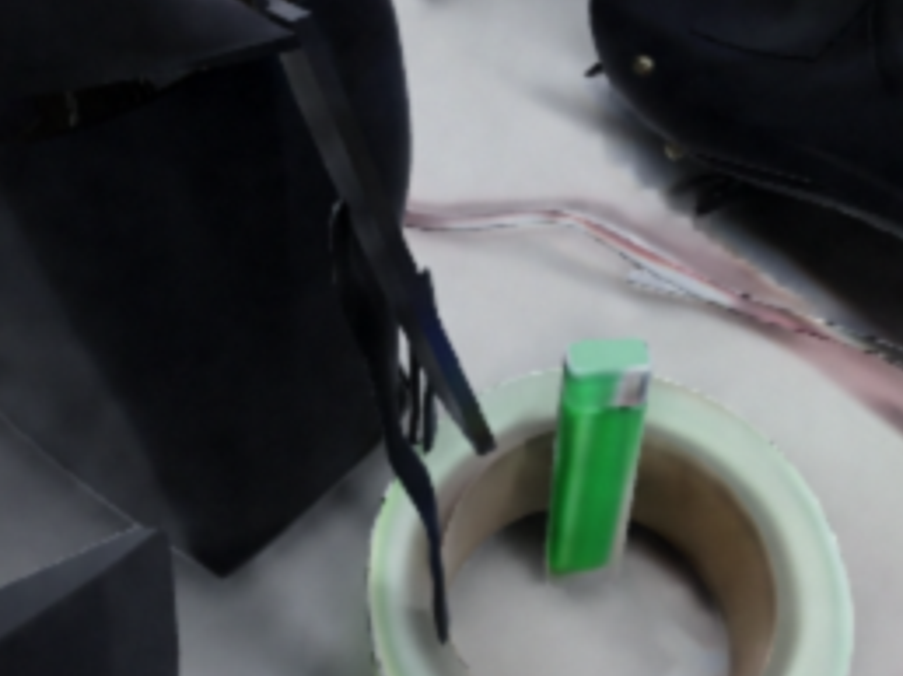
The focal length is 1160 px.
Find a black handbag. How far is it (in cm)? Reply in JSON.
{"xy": [197, 208], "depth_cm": 20.5}
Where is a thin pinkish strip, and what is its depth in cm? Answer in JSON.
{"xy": [673, 274], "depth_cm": 37.5}
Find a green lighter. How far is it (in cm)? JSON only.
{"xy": [610, 471], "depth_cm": 28.5}
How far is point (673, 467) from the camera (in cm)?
29.8
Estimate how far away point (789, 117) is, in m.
0.341
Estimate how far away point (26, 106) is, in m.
0.377
